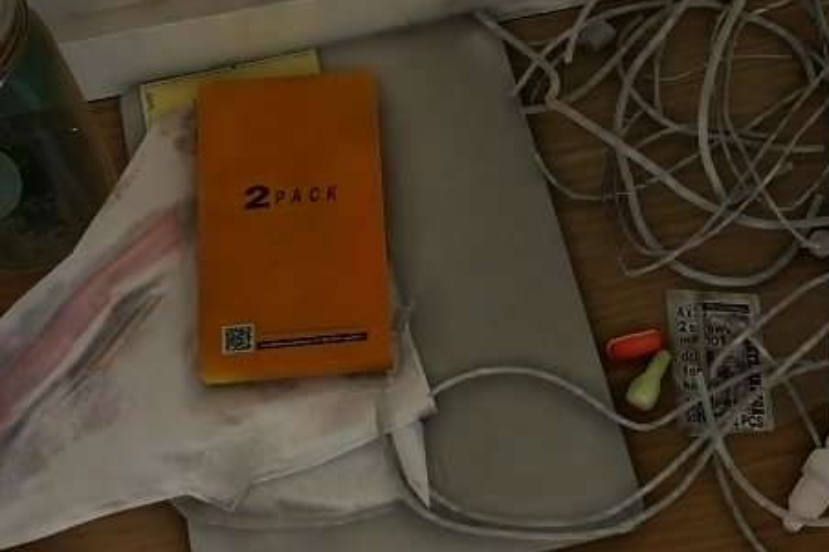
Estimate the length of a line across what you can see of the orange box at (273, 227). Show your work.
Actual span ~ 9.5 cm
Edges: (198, 233), (383, 220)
Span in the image = sqrt((383 - 198)**2 + (233 - 220)**2) = 185 px
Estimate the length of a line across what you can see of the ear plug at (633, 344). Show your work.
Actual span ~ 2.8 cm
Edges: (607, 351), (660, 338)
Span in the image = sqrt((660 - 607)**2 + (351 - 338)**2) = 55 px
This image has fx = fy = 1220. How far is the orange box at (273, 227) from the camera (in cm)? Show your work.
Depth = focal length * actual span / span in the image = 1220 * 9.5 / 185 = 62.6 cm
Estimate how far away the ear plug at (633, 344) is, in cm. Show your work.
Depth = focal length * actual span / span in the image = 1220 * 2.8 / 55 = 62.1 cm
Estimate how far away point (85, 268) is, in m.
0.616
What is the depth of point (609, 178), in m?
0.668
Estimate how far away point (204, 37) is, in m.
0.663
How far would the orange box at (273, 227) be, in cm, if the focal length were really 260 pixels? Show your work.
Depth = focal length * actual span / span in the image = 260 * 9.5 / 185 = 13.4 cm
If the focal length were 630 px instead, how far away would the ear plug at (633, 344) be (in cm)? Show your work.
Depth = focal length * actual span / span in the image = 630 * 2.8 / 55 = 32.1 cm
